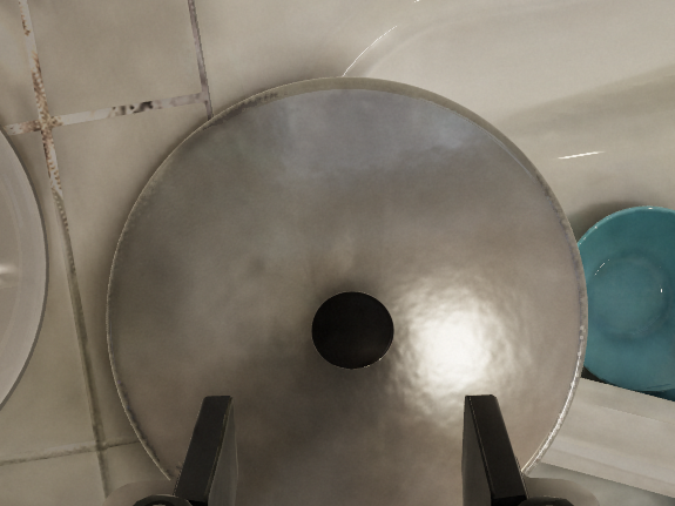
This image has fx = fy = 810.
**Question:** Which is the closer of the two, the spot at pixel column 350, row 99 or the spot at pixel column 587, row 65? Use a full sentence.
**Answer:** Of the spot at pixel column 350, row 99 and the spot at pixel column 587, row 65, the shallower in depth is the spot at pixel column 350, row 99.

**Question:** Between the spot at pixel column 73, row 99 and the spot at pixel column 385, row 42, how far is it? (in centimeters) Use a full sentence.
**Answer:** Measured point to point, the spot at pixel column 385, row 42 and the spot at pixel column 73, row 99 are 11.0 centimeters apart.

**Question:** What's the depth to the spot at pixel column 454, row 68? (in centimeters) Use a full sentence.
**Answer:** The estimated depth of the spot at pixel column 454, row 68 from the camera is 34.8 centimeters.

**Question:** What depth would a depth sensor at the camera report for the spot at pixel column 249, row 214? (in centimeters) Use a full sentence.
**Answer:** Looking through the camera, the spot at pixel column 249, row 214 is about 25.4 centimeters away.

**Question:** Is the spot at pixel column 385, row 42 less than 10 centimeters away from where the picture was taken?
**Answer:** no

